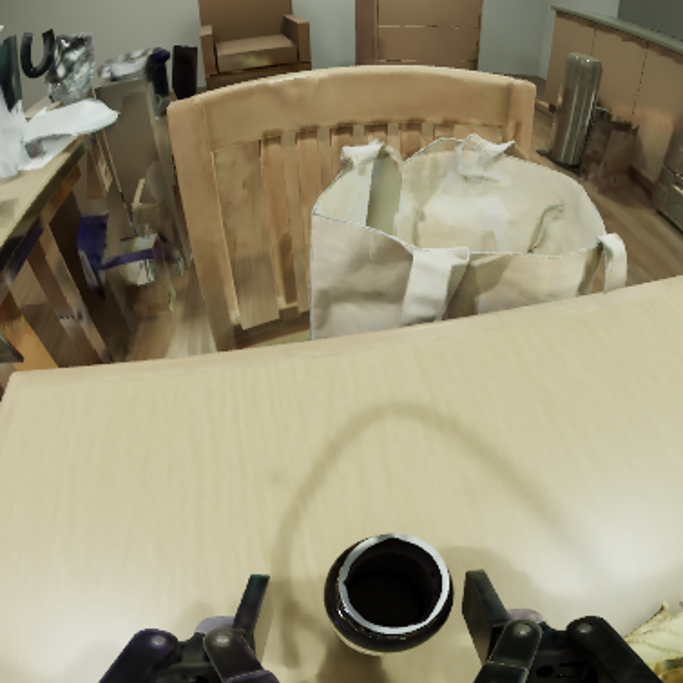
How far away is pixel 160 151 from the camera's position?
4.063 ft

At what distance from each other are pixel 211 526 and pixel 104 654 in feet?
0.323

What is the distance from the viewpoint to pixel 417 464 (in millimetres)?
247

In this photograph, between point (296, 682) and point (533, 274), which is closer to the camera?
point (296, 682)

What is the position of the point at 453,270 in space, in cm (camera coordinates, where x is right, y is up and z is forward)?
(8.6, 5.3, 32.7)

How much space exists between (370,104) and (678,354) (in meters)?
0.432

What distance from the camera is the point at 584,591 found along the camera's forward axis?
0.611 ft

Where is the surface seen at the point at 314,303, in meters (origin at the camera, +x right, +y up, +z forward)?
(-0.026, 0.037, 0.425)

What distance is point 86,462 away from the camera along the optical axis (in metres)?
0.244

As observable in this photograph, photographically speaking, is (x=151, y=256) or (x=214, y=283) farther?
(x=151, y=256)

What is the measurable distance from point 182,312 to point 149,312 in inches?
4.59

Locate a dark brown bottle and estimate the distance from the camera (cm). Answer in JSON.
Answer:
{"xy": [399, 602], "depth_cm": 19.1}

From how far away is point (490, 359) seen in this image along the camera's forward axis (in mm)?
297

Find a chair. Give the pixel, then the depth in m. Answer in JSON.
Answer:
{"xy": [319, 89], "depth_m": 0.457}

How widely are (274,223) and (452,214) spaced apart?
228 mm

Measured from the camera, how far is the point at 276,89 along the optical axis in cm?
44.5

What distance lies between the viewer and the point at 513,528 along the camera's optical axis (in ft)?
0.711

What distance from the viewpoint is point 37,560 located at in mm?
196
